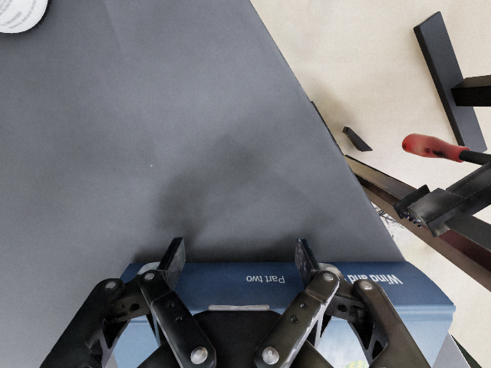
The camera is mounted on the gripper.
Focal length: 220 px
Query: how much do we shift the wrist sideways to center the fingers on pixel (x=446, y=219)
A: 0.181 meters to the right
B: 0.181 meters to the left
Result: A
Query: After going 0.04 meters forward, am I still short of pixel (x=436, y=152)?
A: Yes
B: No
Result: A
Query: For the gripper to line up with pixel (x=446, y=219), what vertical move in the gripper frame is needed?
Result: 0.009 meters up
Query: What is the fingertip distance to pixel (x=482, y=178)?
A: 0.136 meters
B: 0.227 meters
Result: B
Query: Is pixel (x=436, y=152) to your left, gripper-wise?
A: No
B: Yes
Result: A
